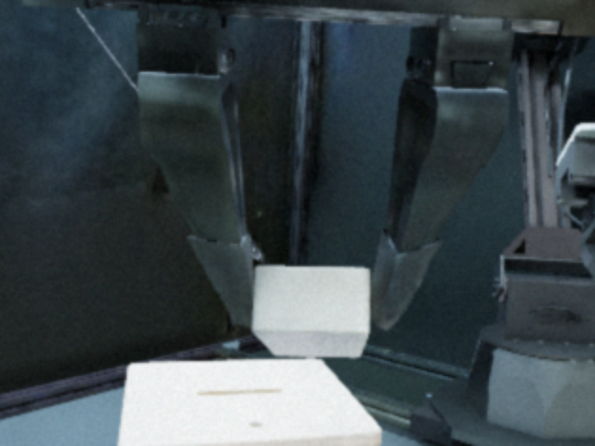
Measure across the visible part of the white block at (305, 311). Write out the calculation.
True span ≈ 3.6 cm
Edge pixels: (253, 311), (369, 311)
Span in the image = 369 - 253 = 116 px
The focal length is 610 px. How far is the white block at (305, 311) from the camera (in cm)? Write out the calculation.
Distance = focal length * true span / span in the image = 610 * 3.6 / 116 = 18.9 cm
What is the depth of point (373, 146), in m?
0.835
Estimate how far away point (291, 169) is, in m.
0.916
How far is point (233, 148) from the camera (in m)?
0.190
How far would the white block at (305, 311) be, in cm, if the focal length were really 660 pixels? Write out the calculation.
Distance = focal length * true span / span in the image = 660 * 3.6 / 116 = 20.5 cm
